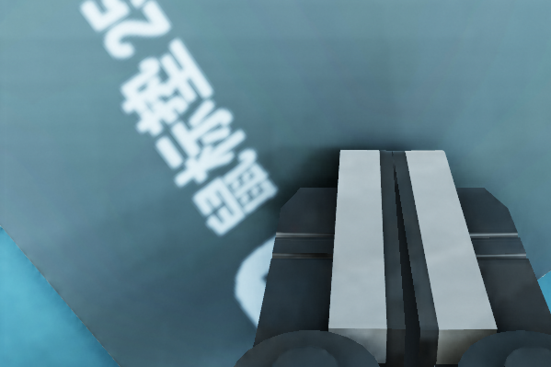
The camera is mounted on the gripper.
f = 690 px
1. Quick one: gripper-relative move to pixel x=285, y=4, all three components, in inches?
0.6 inches to the left; 1.0 inches up; 0.6 inches forward
